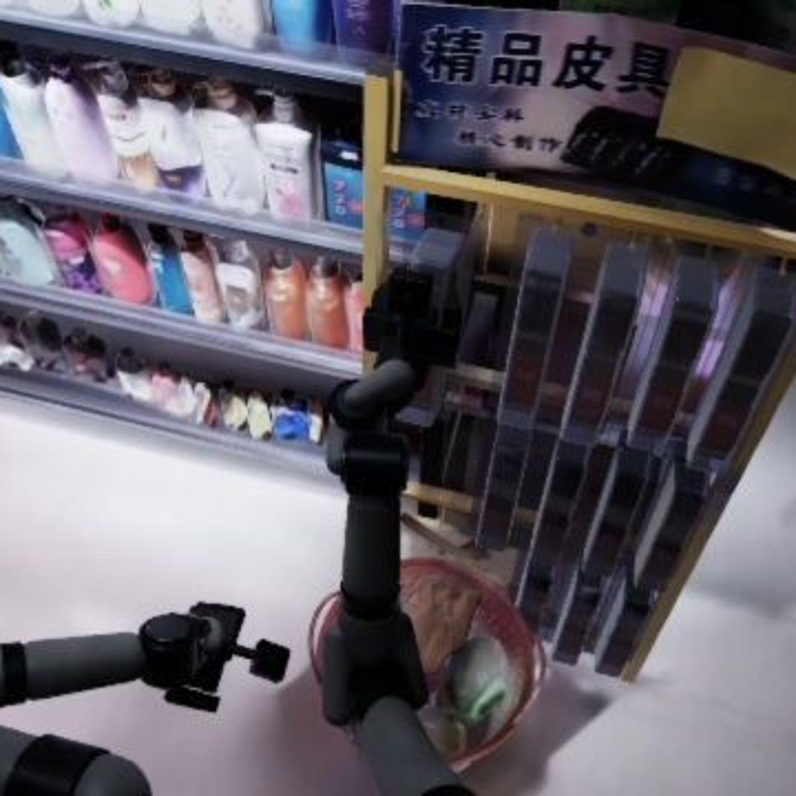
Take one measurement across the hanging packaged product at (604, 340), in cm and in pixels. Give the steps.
Physical size ≈ 8.2 cm
Endpoints: (569, 331), (638, 349)
Apparent size = sqrt((638 - 569)^2 + (349 - 331)^2) = 71 px
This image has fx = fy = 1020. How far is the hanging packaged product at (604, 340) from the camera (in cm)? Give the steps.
Depth = focal length * physical size / apparent size = 1020 * 8.2 / 71 = 117.8 cm
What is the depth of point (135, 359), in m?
2.00
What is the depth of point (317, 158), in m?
1.37
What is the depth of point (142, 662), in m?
1.09
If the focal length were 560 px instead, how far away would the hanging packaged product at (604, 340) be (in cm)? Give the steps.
Depth = focal length * physical size / apparent size = 560 * 8.2 / 71 = 64.7 cm
